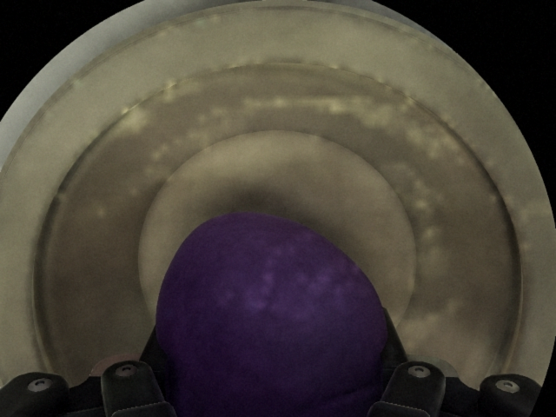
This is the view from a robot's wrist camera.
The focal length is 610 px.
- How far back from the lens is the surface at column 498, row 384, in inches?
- approx. 5.4 inches
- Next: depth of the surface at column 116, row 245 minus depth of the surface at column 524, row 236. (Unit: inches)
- approx. 1.3 inches
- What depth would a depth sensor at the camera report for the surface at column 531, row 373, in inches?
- approx. 6.6 inches
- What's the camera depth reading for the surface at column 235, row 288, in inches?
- approx. 5.7 inches
